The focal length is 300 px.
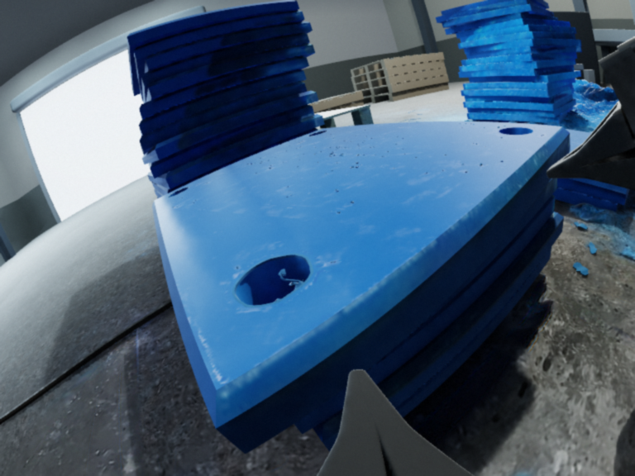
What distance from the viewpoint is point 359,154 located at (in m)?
0.310

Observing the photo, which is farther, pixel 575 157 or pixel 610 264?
pixel 610 264

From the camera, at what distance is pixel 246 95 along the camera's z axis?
0.580 m

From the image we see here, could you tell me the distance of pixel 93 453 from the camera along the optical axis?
27.6 cm

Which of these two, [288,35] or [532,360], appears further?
[288,35]

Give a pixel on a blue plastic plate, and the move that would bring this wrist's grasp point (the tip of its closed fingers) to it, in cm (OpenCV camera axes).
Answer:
(332, 278), offset (-0.6, -3.0, 3.7)

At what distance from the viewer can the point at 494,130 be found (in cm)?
26.9

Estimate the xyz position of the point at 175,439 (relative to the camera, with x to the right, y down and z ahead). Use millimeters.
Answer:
(-187, 265, 300)

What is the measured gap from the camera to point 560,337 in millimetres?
272

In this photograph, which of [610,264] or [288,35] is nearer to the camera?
[610,264]

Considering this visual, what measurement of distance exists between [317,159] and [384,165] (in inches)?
4.54

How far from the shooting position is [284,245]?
6.49 inches

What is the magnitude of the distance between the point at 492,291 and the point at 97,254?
65.11 inches

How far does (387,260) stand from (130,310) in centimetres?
74.6

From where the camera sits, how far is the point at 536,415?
21.0cm

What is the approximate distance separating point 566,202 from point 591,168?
1.910ft

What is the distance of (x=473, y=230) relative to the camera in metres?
0.135

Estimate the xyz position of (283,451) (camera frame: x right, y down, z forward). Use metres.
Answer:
(-0.038, 0.234, 0.267)
